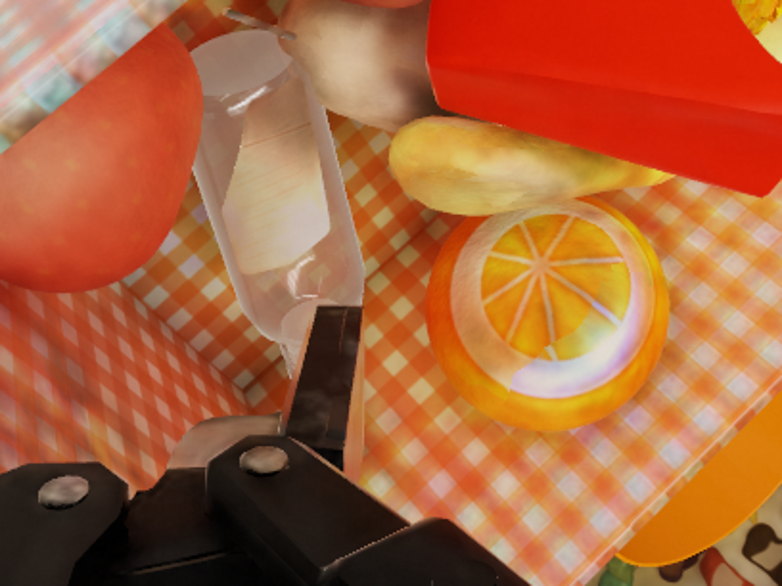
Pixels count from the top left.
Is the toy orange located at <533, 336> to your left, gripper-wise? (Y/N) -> Y
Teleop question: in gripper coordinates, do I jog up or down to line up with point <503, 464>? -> down
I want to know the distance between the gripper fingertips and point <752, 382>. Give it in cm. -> 9.9 cm
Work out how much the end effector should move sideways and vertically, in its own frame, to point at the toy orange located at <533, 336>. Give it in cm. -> left by 1.0 cm / down by 3.3 cm
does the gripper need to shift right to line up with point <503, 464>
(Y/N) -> N
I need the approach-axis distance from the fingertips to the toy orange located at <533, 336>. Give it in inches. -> 2.7 in
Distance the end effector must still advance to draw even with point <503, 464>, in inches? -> 3.1 in
